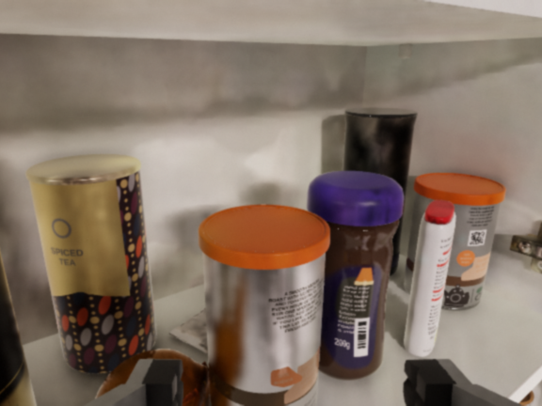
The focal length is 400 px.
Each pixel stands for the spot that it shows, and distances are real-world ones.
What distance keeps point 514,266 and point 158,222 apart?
34.2 centimetres

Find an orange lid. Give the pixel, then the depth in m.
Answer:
[287,230], 0.227 m

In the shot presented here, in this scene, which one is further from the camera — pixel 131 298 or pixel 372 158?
pixel 372 158

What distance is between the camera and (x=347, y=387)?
0.949 ft

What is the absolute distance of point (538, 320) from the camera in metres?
0.371

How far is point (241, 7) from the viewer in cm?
15.6

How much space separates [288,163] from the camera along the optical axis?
44.9cm

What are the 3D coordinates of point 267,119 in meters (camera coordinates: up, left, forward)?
(0.087, 0.004, 0.416)

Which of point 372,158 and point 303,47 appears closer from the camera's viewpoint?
point 372,158

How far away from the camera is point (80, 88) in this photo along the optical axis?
30.1cm

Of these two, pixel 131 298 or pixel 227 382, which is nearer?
pixel 227 382

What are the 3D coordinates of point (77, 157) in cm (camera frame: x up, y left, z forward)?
(3.5, 14.9, 30.2)

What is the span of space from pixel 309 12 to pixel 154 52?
0.197 metres

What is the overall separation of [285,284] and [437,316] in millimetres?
168

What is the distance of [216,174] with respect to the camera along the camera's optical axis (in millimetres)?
396

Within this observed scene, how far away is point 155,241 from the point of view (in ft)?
1.228

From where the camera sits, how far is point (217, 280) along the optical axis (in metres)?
0.214

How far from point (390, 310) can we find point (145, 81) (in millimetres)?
302

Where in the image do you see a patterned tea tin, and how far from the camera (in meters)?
[100, 324], 0.283 meters

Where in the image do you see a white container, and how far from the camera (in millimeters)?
(430, 268), 296 millimeters
